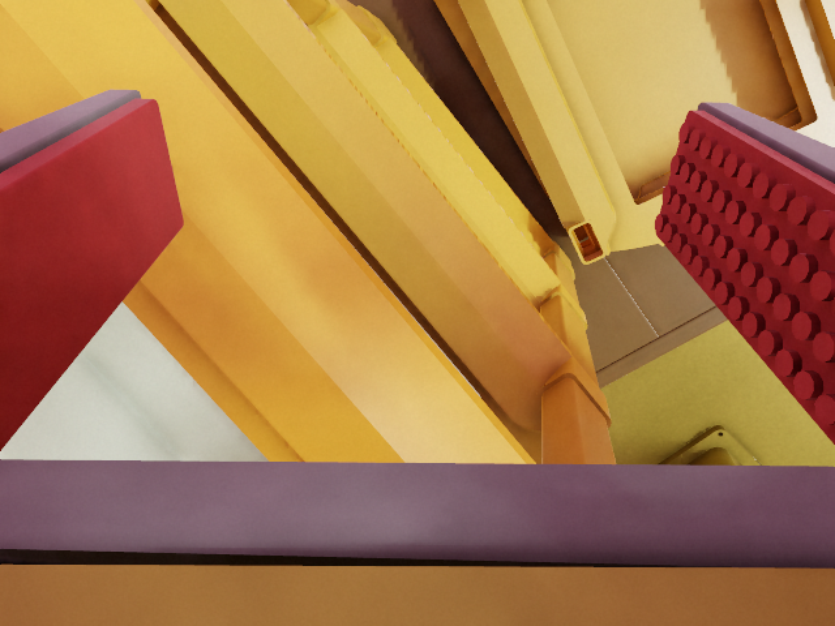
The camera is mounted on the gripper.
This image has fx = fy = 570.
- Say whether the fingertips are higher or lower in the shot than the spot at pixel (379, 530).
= higher
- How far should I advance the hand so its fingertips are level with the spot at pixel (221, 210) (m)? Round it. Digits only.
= 0.03
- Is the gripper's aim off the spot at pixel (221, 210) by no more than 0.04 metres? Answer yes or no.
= no
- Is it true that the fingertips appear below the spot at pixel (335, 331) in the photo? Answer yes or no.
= no
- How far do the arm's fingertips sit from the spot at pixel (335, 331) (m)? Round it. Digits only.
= 0.06
